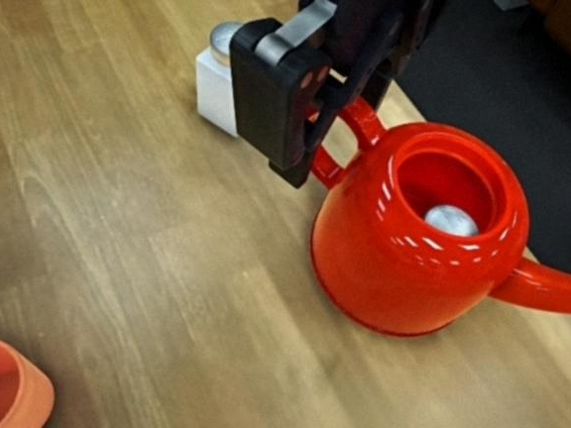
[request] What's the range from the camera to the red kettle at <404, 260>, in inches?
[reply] 7.7
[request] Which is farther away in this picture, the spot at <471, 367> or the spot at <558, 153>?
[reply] spot at <558, 153>
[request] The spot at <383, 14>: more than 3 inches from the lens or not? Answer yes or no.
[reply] Yes.
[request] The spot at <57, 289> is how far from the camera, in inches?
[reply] 9.6
